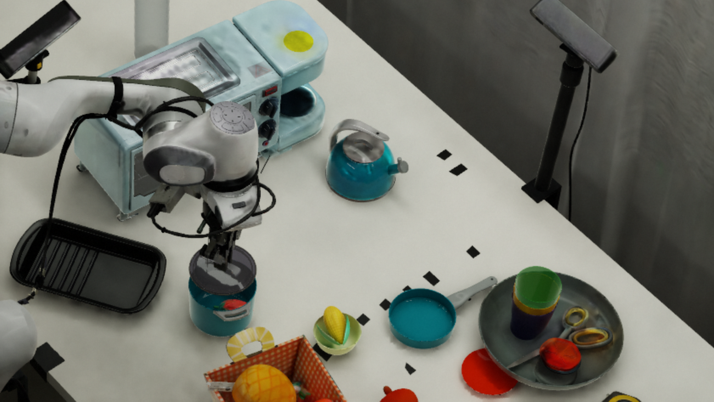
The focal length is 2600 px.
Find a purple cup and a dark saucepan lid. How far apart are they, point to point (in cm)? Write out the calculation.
Purple cup: pixel (520, 319), depth ≈ 432.3 cm
Dark saucepan lid: pixel (220, 281), depth ≈ 424.8 cm
Offset across the image ≈ 49.6 cm
Depth offset = 432.3 - 424.8 = 7.5 cm
Total distance = √(offset across the image² + depth offset²) = √(49.6² + 7.5²) = 50.2 cm
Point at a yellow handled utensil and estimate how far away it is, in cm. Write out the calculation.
Location: (598, 342)
Edge pixels: (562, 317), (609, 344)
Size in pixels = √((609 - 562)² + (344 - 317)²) = 54 px
Physical size ≈ 9.4 cm
Distance from the camera = focal length · physical size / size in pixels = 2600 · 9.4 / 54 = 452.6 cm
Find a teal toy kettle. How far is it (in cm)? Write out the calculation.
Location: (378, 180)
Edge pixels: (329, 136), (390, 190)
Size in pixels = √((390 - 329)² + (190 - 136)²) = 81 px
Physical size ≈ 14.6 cm
Distance from the camera = focal length · physical size / size in pixels = 2600 · 14.6 / 81 = 468.6 cm
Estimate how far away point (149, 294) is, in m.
4.342
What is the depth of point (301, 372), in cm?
423.5
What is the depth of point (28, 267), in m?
4.386
